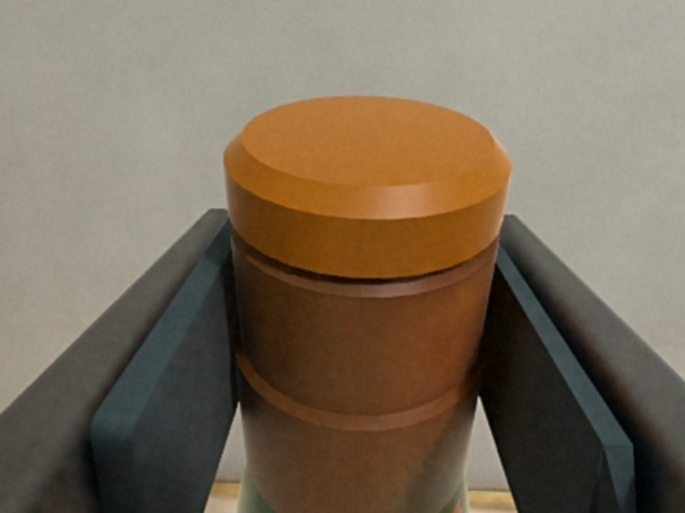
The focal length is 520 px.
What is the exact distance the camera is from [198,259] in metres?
0.06

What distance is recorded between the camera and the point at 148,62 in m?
0.19

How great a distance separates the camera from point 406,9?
0.17 m

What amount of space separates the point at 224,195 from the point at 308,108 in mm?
166

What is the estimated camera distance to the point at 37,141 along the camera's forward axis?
0.21 m

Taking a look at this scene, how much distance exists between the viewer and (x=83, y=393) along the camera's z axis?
0.128 ft

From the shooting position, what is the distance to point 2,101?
0.20 m

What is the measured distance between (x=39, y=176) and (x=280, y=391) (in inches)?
8.09

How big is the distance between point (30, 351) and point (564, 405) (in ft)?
0.96

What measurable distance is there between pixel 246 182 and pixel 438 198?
0.056 feet

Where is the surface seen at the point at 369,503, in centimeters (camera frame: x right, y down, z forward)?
(0.3, 2.7, 6.2)

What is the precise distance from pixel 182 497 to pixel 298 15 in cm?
16.7

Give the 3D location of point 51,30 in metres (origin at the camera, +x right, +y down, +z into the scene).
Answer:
(-0.105, -0.083, 0.183)

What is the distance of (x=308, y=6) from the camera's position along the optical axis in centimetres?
17.5

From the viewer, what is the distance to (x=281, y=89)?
0.19m

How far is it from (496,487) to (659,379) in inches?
12.55

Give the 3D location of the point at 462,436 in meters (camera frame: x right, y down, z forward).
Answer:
(0.014, 0.021, 0.065)

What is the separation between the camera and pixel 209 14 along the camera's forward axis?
17.8cm
